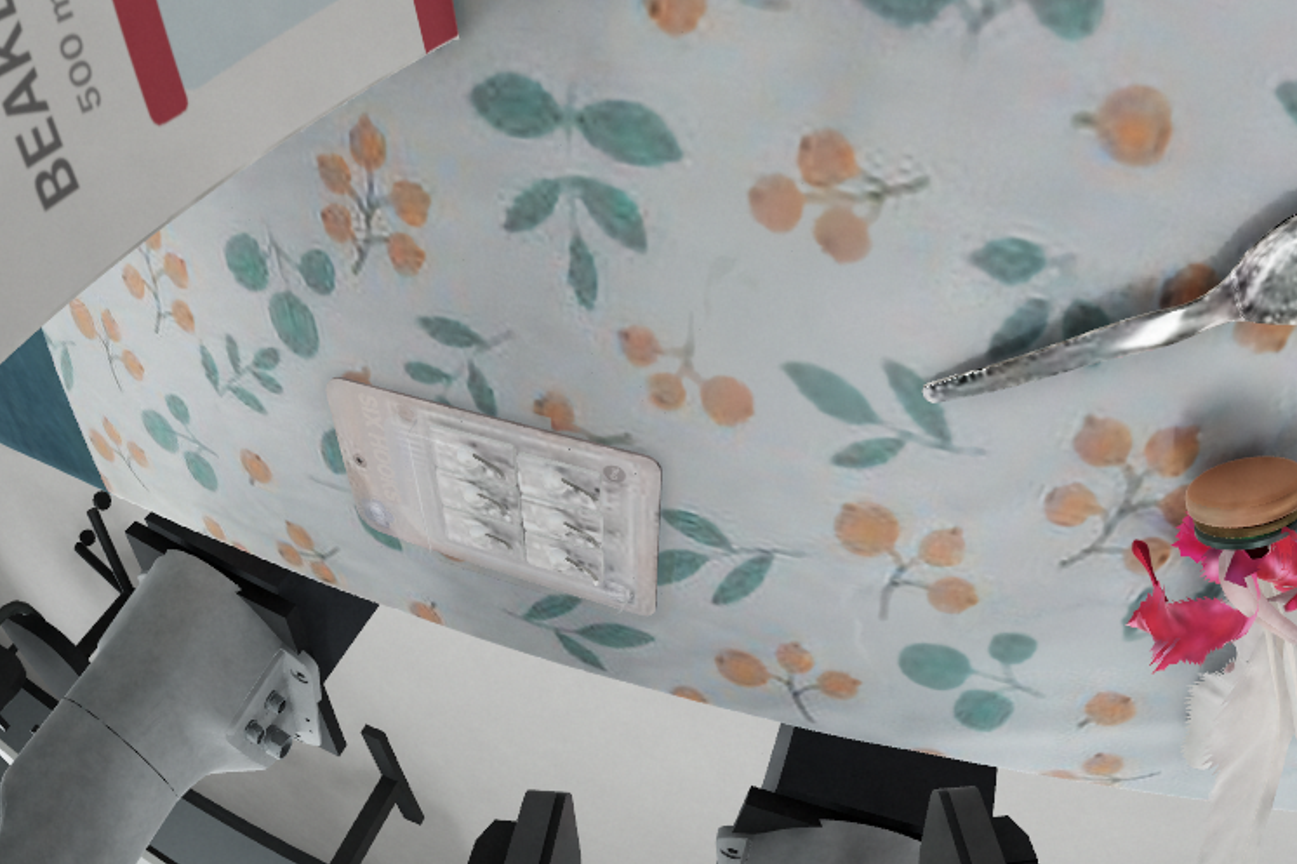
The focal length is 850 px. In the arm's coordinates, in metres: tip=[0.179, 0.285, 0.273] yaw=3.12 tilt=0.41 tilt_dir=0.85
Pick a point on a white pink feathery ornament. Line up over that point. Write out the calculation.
White pink feathery ornament: at (1261, 605)
Spot straight below the gripper: (897, 294)
Error right in the image ≈ 0.147 m
Error up in the image ≈ -0.069 m
Image right, in the arm's axes = (cos(yaw), sin(yaw)) = (cos(3.12), sin(3.12)) = (-1.000, 0.022)
Image up, in the arm's axes = (-sin(yaw), cos(yaw)) = (-0.022, -1.000)
Move = error right × image right + error up × image up = 0.147 × (-1.000, 0.022) + (-0.069) × (-0.022, -1.000) = (-0.145, 0.072) m
Goal = tip + move = (0.179, 0.285) + (-0.145, 0.072) = (0.034, 0.357) m
Length of the move = √((-0.145)² + 0.072²) = 0.162 m
Lined up to begin with (within 0.02 m)? 0.162 ≥ 0.02, so no
